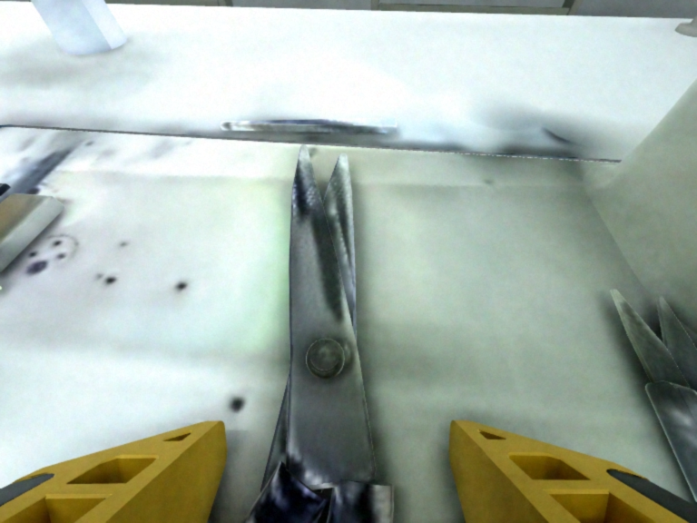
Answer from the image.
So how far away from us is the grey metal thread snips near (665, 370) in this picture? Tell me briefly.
Estimated at 9.0cm.
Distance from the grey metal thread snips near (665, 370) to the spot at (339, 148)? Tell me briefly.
Just about 17.6cm.
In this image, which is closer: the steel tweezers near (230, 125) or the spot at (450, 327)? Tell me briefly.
Closer: the spot at (450, 327)
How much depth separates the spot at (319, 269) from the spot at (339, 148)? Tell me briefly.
About 6.7cm further away.
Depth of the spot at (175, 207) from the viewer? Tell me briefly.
Roughly 14.2cm from the viewpoint.
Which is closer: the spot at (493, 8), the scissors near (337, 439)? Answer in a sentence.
That's the scissors near (337, 439).
